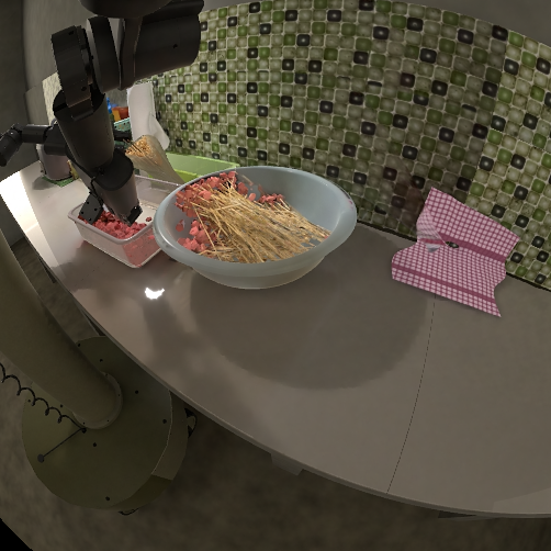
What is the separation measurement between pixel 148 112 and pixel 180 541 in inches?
55.95

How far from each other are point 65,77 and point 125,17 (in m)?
0.065

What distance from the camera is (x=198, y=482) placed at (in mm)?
793

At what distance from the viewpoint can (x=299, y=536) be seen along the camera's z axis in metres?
0.648

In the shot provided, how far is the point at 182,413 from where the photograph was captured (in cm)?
77.3

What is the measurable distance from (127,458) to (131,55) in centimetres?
82.5

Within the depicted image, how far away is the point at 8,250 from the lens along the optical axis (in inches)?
13.07

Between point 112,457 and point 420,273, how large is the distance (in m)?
0.884

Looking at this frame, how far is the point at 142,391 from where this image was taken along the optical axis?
0.708m

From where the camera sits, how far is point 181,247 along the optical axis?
37.1 cm

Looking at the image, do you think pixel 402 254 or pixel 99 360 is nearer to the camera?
pixel 402 254

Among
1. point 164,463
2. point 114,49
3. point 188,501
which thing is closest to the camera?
point 114,49

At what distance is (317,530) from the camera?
66.0 cm

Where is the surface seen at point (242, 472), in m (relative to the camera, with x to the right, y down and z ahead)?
(-0.137, 0.725, 0.833)

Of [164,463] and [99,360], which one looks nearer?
[164,463]

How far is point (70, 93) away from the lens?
11.2 centimetres

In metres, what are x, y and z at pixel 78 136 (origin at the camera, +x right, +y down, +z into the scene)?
(-0.163, -0.106, 0.163)

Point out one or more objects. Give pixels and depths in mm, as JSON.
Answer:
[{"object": "pink checked cloth", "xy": [481, 267], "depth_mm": 480}]
